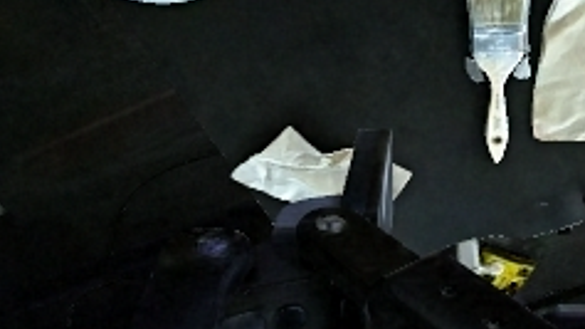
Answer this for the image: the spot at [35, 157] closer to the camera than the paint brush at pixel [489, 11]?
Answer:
No.
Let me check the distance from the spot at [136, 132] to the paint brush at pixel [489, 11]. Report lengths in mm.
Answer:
1164 millimeters.
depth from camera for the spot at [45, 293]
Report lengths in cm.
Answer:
197 centimeters.
